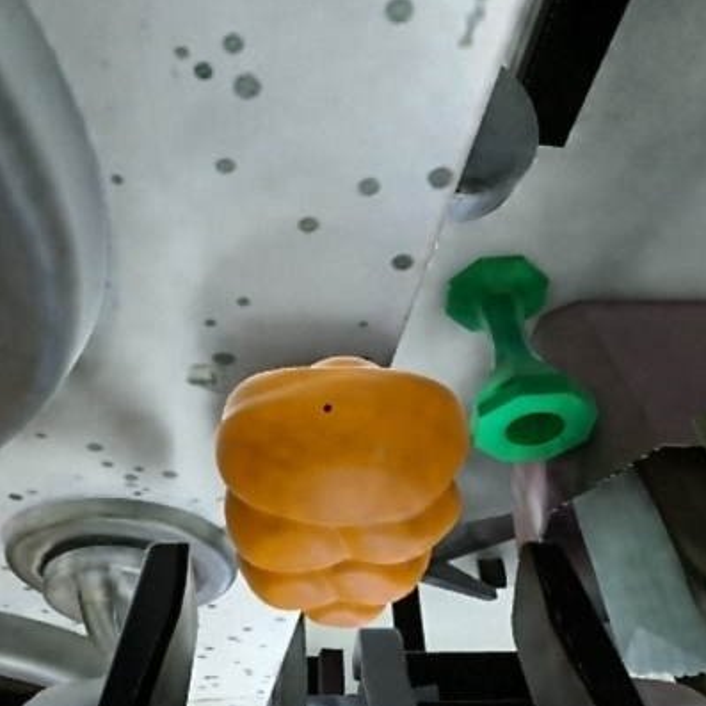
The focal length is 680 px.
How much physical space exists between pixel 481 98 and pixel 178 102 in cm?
3.5

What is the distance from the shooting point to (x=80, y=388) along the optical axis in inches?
4.53

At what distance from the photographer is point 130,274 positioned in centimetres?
9.6

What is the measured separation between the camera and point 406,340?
3.182ft

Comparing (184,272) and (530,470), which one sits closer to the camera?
(184,272)

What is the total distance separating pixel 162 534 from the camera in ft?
0.481

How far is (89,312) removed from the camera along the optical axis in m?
0.094

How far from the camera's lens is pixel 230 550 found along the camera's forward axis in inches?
6.23

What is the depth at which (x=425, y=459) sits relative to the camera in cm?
9.0

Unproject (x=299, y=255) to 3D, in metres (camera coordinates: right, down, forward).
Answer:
(-0.008, -0.014, 0.095)

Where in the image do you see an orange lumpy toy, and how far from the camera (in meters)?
(306, 529), 0.105 meters

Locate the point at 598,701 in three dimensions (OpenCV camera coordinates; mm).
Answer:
(32, 45, 95)

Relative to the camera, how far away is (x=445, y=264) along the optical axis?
86.3 centimetres

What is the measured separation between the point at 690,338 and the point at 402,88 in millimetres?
892

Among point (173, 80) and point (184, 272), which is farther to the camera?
point (184, 272)

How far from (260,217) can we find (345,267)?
0.049ft

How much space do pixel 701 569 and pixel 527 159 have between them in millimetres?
647

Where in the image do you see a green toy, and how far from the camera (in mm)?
(527, 401), 727 mm
